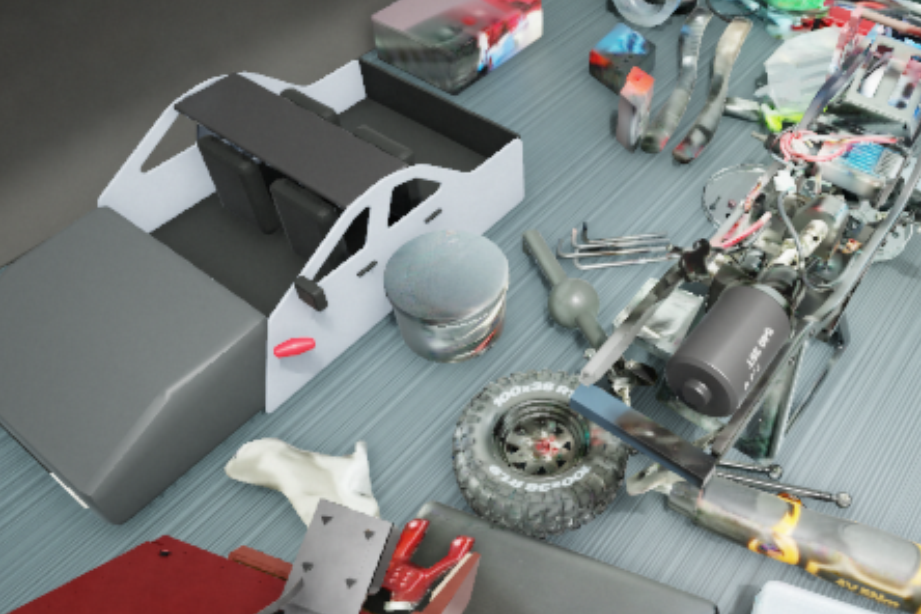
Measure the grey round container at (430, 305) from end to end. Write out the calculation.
True size ≈ 8.8 cm
Edge pixels: (445, 230), (445, 363)
Apparent size = 363 - 230 = 133 px
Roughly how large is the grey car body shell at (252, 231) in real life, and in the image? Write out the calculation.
True size ≈ 36.9 cm
Edge pixels: (10, 436), (423, 87)
Apparent size = √((423 - 10)² + (436 - 87)²) = 541 px
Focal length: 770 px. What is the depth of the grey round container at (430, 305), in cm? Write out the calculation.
Depth = focal length · true size / apparent size = 770 · 8.8 / 133 = 50.9 cm
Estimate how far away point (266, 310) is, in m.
0.50
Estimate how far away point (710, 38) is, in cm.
77.4
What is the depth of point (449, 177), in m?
0.52
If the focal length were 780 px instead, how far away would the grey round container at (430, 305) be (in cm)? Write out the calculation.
Depth = focal length · true size / apparent size = 780 · 8.8 / 133 = 51.6 cm
